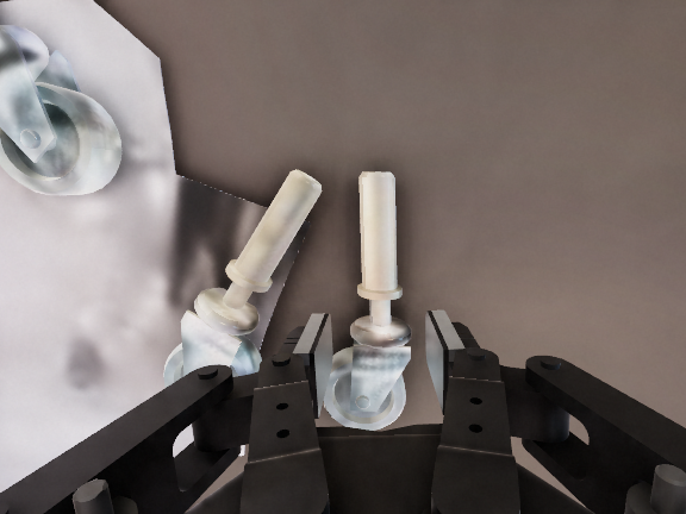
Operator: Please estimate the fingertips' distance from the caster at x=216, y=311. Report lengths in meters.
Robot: approx. 0.064m
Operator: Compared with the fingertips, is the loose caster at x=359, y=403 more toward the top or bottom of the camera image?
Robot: bottom
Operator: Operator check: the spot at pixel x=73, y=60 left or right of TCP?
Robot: left
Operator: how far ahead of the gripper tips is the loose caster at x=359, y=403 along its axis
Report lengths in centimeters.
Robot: approx. 1.3cm
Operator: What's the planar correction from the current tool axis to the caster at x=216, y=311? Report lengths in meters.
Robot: 0.063m left, then 0.010m up
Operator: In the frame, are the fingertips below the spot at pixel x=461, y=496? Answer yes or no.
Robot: no
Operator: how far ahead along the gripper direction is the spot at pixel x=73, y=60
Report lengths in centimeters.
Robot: approx. 2.5cm
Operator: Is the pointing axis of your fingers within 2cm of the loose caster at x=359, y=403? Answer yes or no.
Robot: no
